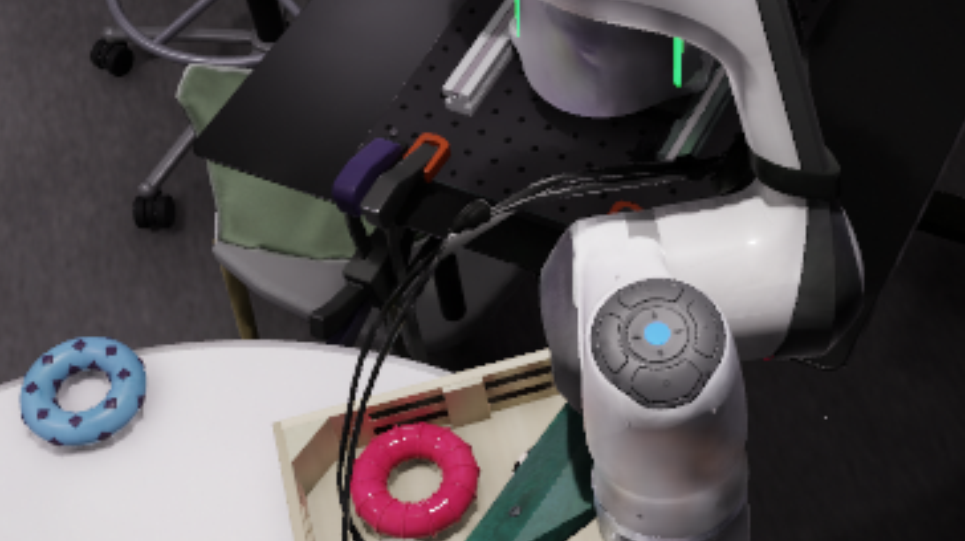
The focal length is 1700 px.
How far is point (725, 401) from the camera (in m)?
0.858
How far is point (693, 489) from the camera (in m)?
0.893
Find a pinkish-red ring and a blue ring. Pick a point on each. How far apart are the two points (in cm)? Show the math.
Pinkish-red ring: at (372, 494), depth ~ 122.3 cm
Blue ring: at (131, 364), depth ~ 130.9 cm
Gap across the image ~ 22.0 cm
Depth gap = 130.9 - 122.3 = 8.6 cm
Straight-line distance = sqrt(gap across the image**2 + depth gap**2) = sqrt(22.0**2 + 8.6**2) = 23.6 cm
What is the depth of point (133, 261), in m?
2.781
